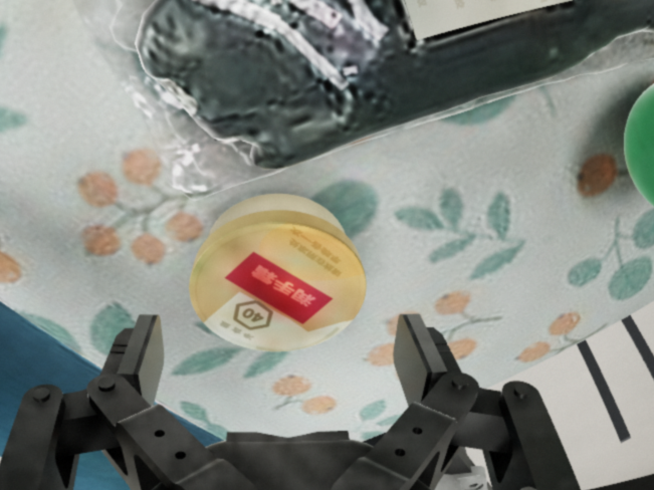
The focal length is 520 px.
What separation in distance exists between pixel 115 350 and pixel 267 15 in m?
0.119

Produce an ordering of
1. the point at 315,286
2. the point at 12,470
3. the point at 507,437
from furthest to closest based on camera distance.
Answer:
the point at 315,286
the point at 507,437
the point at 12,470

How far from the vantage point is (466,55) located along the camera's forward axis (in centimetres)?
16.8

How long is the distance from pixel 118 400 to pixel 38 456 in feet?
0.092

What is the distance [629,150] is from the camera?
0.631 ft

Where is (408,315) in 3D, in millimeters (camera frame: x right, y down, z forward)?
(29, 25, 181)

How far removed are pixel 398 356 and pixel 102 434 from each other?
105 mm

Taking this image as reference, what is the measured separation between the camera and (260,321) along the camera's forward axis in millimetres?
227

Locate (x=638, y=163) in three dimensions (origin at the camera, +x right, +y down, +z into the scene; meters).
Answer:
(0.128, -0.033, 0.187)

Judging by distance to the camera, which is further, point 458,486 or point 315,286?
point 458,486

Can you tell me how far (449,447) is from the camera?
14.7 cm

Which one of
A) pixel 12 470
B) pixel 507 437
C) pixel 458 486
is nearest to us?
pixel 12 470

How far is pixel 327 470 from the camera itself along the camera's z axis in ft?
0.374

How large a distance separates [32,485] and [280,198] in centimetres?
14.8

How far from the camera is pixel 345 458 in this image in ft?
0.387

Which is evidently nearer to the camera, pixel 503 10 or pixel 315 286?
pixel 503 10

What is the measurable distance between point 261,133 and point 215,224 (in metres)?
0.056

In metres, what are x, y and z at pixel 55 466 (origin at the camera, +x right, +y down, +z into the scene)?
(-0.067, 0.057, 0.111)

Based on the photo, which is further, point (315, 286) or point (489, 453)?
point (315, 286)

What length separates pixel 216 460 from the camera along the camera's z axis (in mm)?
106

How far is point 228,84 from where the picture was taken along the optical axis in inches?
6.54

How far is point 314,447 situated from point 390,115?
115 millimetres

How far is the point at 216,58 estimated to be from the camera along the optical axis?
0.162 metres
